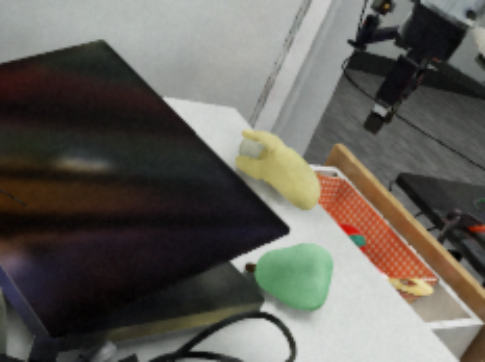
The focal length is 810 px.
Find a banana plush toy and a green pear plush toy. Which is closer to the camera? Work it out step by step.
Banana plush toy: pixel (259, 154), depth ≈ 103.1 cm
Green pear plush toy: pixel (277, 275), depth ≈ 82.8 cm
Depths: 82.8 < 103.1
Closer: green pear plush toy
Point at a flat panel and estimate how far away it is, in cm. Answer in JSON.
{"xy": [292, 50], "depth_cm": 132.0}
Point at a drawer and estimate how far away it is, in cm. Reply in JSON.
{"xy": [452, 298], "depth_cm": 119.0}
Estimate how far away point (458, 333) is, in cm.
113.9
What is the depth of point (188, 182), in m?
0.767
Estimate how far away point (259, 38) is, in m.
1.263
